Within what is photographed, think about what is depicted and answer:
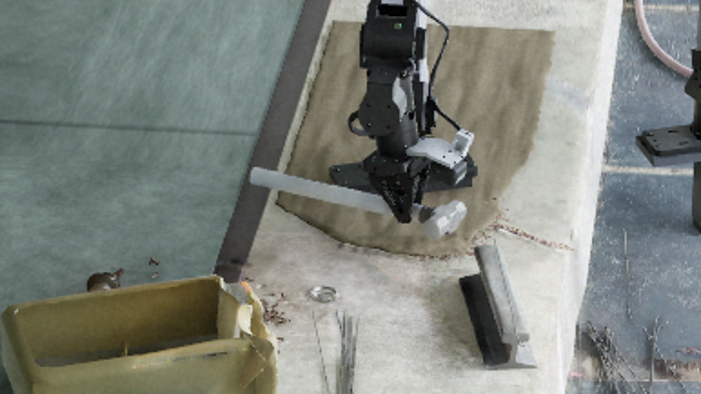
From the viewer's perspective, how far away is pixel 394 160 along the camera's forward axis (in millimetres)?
4460

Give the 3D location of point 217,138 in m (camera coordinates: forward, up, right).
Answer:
(4.846, 0.083, -0.191)

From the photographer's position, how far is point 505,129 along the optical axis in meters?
4.87

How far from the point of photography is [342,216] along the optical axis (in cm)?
461.0

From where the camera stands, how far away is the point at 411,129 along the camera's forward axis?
4475 mm

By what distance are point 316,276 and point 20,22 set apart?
3.124 ft

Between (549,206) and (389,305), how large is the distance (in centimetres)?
37.0

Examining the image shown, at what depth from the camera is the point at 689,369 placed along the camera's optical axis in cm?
452.4

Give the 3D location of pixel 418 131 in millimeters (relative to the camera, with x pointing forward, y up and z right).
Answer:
(4500, 87, 91)

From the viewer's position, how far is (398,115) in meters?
4.38

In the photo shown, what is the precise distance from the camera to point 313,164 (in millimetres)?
4759

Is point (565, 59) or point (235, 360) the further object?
point (565, 59)

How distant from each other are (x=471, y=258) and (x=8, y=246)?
0.62 m

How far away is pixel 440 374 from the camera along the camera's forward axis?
4259 mm

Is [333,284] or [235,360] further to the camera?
[333,284]

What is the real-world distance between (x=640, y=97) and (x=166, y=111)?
79.6 centimetres

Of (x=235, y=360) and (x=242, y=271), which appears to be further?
(x=242, y=271)
